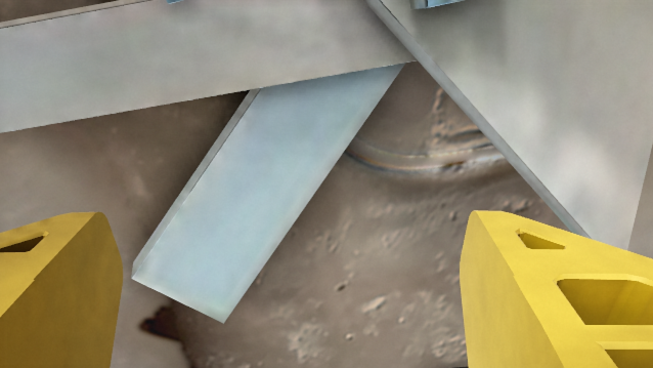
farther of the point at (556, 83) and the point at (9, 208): The point at (9, 208).
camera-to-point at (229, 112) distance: 27 cm.
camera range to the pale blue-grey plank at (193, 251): 27 cm.
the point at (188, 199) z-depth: 26 cm.
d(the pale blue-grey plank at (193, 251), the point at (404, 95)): 12 cm.
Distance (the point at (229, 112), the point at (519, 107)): 13 cm.
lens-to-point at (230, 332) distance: 32 cm.
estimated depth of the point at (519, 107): 22 cm.
